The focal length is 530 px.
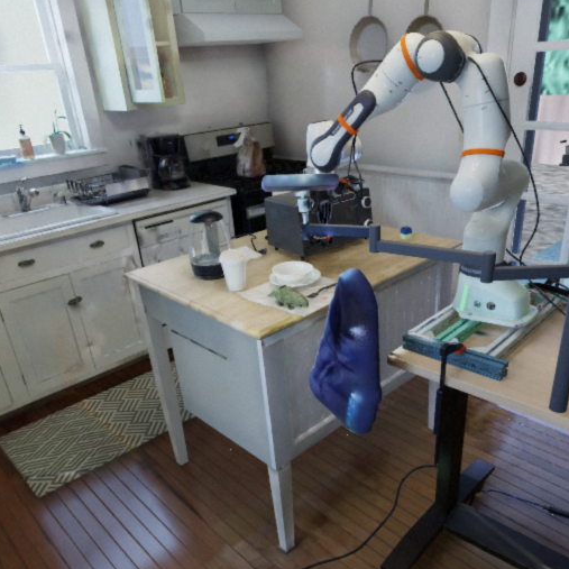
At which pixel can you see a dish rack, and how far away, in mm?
(115, 190), 3055 mm

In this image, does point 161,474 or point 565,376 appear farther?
point 161,474

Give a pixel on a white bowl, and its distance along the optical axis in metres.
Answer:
[287,269], 1.813 metres

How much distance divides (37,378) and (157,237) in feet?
3.223

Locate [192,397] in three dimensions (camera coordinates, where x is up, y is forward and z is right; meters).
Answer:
(-0.423, 1.941, -0.341)

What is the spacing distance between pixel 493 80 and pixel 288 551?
1592mm

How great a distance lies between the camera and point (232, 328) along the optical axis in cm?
156.8

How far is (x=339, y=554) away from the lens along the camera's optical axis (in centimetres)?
177.8

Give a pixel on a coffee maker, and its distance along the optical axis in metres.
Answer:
(168, 146), 3.317 metres

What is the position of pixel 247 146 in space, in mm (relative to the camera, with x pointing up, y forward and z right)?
(838, 3371, -224)

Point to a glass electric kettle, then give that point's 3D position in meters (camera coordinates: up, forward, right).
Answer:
[205, 262], at (0.071, 1.817, -0.264)

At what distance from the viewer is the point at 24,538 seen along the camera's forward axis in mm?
1971

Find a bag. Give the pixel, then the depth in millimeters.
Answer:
[253,167], 3397 millimeters

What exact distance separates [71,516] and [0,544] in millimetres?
255

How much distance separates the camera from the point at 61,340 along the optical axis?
110.30 inches

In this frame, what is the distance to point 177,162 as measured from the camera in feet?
10.945

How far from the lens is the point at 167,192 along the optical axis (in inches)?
130.32

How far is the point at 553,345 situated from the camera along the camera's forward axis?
134.4cm

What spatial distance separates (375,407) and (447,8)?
8.004 feet

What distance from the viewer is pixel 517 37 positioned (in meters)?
2.656

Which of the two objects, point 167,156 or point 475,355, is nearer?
point 475,355
